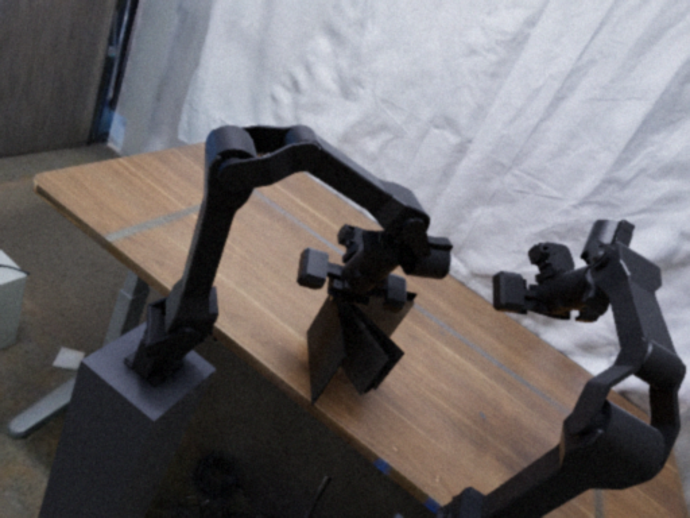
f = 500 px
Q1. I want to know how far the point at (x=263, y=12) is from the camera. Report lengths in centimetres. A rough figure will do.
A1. approximately 140 cm

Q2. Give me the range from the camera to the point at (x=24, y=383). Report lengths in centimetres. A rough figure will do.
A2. approximately 155 cm

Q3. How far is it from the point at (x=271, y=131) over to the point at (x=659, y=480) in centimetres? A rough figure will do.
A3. approximately 117 cm

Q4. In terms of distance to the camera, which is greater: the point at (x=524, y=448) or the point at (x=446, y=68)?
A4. the point at (x=446, y=68)

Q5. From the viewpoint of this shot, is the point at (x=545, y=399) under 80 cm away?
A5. nope

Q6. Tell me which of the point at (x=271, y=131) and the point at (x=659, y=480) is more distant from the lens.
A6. the point at (x=659, y=480)

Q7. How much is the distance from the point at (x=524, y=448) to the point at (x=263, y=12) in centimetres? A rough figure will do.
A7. approximately 129 cm

